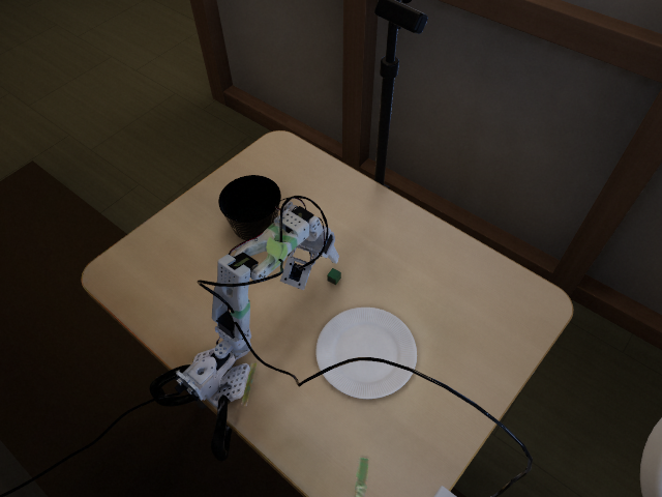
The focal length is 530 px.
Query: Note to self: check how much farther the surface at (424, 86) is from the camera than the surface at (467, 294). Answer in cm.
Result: 73 centimeters.
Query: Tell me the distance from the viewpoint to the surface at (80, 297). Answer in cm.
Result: 190 centimeters.
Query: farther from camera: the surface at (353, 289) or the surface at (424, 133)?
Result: The surface at (424, 133).
